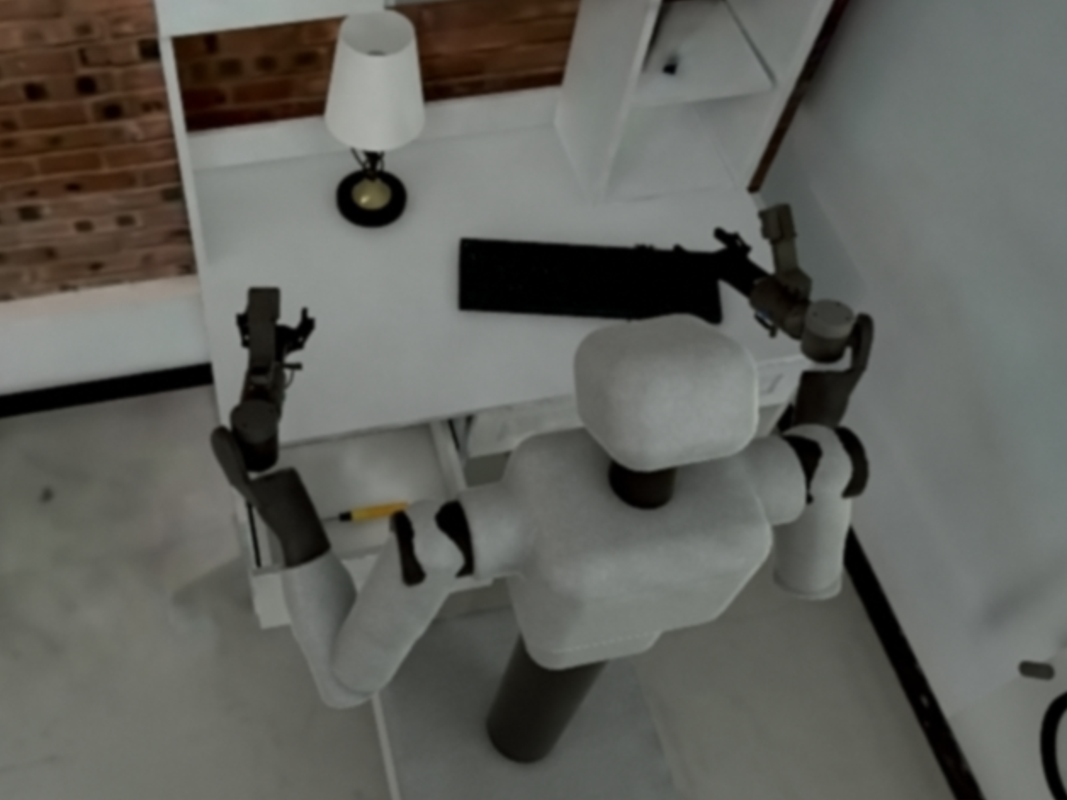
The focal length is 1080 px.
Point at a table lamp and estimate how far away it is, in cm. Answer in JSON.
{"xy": [371, 124], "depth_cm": 170.1}
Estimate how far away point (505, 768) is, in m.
1.891
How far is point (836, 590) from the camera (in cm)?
145.0
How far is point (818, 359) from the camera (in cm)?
148.2
